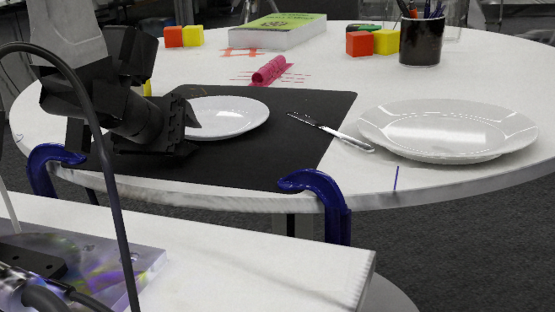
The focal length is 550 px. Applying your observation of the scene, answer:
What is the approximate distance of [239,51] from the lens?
1.428 m

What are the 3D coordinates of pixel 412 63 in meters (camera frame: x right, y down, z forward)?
(0.282, -0.194, 1.193)

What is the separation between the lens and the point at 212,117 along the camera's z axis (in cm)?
92.8

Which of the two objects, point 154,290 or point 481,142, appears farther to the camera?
point 481,142

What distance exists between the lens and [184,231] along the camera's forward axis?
55.9 centimetres

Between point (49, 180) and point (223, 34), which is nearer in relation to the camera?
point (49, 180)

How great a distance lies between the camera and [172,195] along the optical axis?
70.4 centimetres

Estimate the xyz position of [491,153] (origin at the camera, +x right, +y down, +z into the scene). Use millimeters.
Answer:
(263, -2, 709)

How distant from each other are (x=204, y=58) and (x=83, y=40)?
0.838 m

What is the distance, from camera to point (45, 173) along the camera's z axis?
31.63 inches

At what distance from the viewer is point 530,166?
74.3 centimetres

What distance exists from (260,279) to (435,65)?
2.794 feet

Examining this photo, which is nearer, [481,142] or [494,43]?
[481,142]

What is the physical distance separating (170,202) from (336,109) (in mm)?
380

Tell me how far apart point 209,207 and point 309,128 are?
0.257 meters

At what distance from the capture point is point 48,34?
52.8 cm

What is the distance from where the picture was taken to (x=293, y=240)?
537mm
